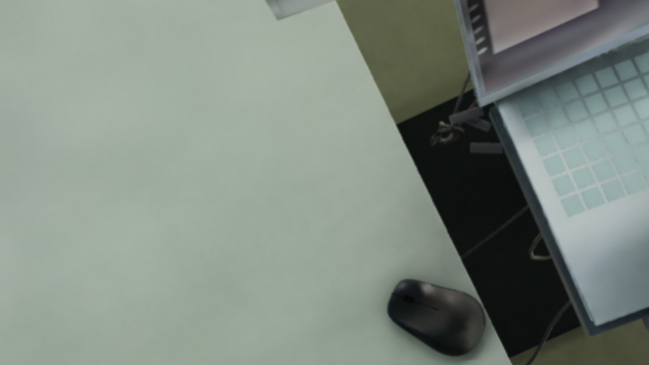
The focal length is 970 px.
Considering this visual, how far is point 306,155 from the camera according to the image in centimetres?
104.6

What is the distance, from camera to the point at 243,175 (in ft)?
3.447

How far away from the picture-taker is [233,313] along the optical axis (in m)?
1.012

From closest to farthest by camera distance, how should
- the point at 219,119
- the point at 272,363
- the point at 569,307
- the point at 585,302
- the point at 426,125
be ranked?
the point at 585,302 → the point at 272,363 → the point at 219,119 → the point at 569,307 → the point at 426,125

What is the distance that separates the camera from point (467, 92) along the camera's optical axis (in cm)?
178.2

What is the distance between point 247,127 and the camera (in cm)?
106.4

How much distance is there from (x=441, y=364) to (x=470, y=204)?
0.784 meters

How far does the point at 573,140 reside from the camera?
2.795 ft

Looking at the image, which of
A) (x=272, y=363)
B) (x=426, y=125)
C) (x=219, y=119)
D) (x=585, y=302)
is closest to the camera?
(x=585, y=302)

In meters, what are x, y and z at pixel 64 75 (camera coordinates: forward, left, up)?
(1.114, 0.301, 0.124)

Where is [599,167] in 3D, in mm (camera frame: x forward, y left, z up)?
(844, -236, 13)

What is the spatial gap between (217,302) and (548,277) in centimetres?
82.2

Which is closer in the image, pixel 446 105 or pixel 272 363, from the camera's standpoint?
pixel 272 363

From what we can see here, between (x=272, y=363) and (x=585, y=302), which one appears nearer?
(x=585, y=302)

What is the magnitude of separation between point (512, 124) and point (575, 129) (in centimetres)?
5.4

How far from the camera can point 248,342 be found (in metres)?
1.002

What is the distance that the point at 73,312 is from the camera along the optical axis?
40.86 inches

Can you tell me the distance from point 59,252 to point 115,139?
0.460 ft

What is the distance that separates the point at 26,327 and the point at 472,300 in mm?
475

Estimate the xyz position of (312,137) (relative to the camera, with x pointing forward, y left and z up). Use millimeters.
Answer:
(1050, 14, 49)

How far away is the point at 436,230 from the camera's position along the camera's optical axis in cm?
100.4

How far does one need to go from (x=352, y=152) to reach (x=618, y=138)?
294 millimetres

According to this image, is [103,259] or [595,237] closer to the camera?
[595,237]
